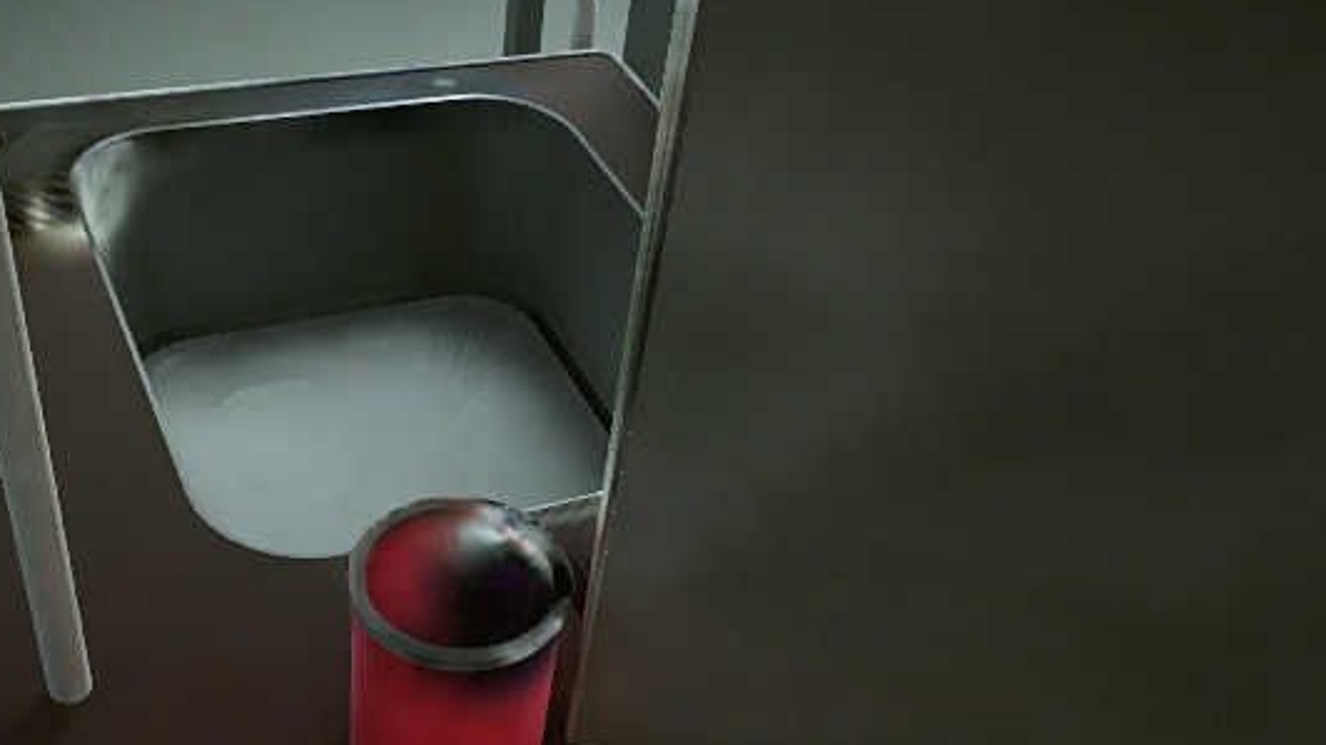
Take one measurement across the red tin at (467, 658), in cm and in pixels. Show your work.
True span ≈ 7.8 cm
Edges: (351, 663), (555, 655)
Span in pixels = √((555 − 351)² + (663 − 655)²) = 204 px
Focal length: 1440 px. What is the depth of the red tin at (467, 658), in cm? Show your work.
Depth = focal length × true span / span in pixels = 1440 × 7.8 / 204 = 55.1 cm
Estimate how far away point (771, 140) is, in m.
0.41
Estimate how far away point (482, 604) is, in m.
0.54
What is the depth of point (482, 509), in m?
0.56
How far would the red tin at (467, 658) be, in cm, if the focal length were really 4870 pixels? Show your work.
Depth = focal length × true span / span in pixels = 4870 × 7.8 / 204 = 186.2 cm
